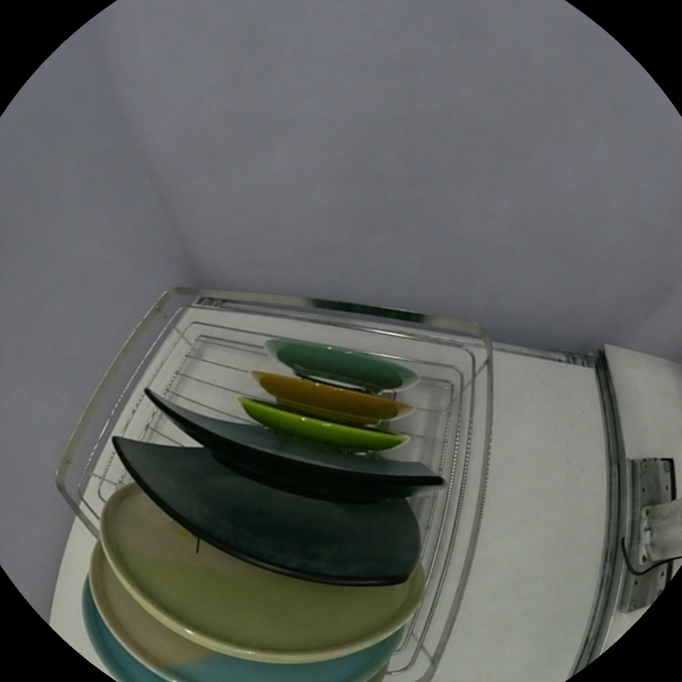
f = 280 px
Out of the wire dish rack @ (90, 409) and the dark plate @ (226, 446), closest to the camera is the dark plate.
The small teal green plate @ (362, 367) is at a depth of 20.2 centimetres.
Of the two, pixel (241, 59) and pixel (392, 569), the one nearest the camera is pixel (392, 569).
